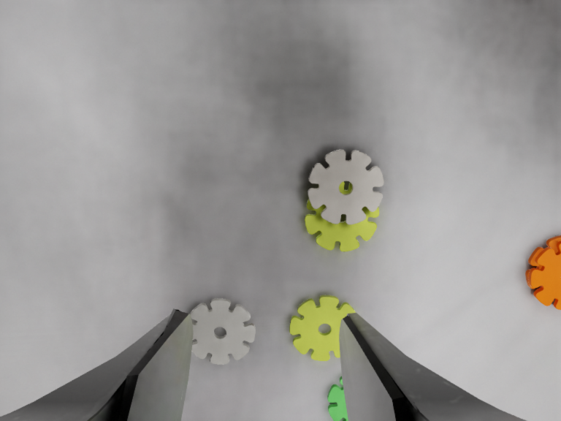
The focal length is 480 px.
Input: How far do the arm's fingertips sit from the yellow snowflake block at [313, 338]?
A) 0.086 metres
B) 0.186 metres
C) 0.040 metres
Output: A)
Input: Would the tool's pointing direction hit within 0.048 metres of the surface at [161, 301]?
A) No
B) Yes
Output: A)
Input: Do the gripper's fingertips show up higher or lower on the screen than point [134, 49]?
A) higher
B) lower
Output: B)
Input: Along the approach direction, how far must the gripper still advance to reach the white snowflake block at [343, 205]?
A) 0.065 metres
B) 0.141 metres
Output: A)
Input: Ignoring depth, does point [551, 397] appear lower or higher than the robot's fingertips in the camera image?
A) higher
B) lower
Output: B)
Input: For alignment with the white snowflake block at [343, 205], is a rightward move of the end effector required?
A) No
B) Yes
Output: B)
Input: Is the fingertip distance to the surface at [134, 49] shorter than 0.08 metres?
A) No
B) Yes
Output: A)
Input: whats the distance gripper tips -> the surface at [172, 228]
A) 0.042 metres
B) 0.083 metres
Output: B)
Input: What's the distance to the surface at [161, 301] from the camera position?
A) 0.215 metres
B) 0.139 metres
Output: A)
